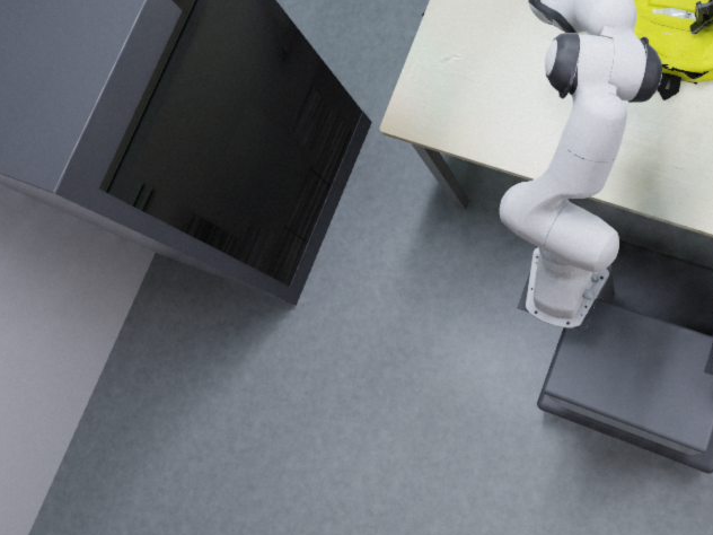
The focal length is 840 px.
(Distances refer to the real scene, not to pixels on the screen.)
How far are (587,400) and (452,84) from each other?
2.868ft

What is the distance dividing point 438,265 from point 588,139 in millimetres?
1407

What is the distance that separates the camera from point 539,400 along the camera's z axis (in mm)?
2500

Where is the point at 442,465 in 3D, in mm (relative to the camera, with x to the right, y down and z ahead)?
(279, 634, 2691)

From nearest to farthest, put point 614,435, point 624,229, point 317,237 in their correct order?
point 614,435
point 624,229
point 317,237

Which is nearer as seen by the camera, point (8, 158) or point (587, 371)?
point (8, 158)

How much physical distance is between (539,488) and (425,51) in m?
1.372

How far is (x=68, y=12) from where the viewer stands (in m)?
1.893

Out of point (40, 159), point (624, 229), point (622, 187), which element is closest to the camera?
point (40, 159)

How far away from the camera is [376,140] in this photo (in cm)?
302.5

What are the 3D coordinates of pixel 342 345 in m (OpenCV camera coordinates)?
(-0.045, 0.267, 2.891)

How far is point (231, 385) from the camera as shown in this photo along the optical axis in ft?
9.804

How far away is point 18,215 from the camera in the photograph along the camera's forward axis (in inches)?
100.93

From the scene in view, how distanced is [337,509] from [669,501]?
1.046 m

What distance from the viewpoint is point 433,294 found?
9.276ft

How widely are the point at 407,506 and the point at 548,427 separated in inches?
20.38

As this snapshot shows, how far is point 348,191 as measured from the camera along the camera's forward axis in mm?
3015

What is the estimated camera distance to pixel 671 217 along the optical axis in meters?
1.905

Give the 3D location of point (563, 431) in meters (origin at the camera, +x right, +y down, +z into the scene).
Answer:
(0.650, 0.516, 2.592)

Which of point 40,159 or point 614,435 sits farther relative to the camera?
point 614,435

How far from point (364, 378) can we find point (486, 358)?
16.54 inches

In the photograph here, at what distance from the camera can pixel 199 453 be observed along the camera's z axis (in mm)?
2970
